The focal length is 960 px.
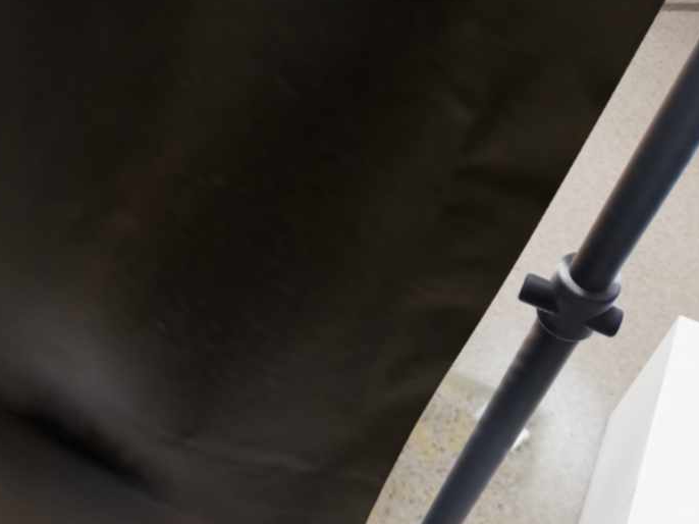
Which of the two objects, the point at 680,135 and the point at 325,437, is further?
the point at 325,437

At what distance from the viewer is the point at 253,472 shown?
23.89 inches

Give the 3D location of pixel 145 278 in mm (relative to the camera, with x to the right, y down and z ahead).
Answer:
(-111, 9, 513)

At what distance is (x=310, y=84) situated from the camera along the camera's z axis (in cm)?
38.4

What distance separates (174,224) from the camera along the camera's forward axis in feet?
1.57

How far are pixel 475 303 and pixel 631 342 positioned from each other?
1534 millimetres

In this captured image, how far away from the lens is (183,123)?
431mm

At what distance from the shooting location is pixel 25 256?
55.2 centimetres

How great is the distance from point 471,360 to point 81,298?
4.340 feet

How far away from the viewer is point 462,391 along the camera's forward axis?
176.6 centimetres

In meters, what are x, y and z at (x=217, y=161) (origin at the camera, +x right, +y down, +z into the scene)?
(-0.061, -0.046, 0.436)

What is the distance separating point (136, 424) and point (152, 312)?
106 mm

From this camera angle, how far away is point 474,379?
1.79m

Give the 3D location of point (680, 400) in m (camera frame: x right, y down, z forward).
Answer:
(0.474, 0.196, 1.436)

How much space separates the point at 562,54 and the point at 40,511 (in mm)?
657

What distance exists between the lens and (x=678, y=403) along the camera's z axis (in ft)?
4.70

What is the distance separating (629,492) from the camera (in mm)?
1365

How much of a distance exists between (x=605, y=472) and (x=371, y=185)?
1.31 metres
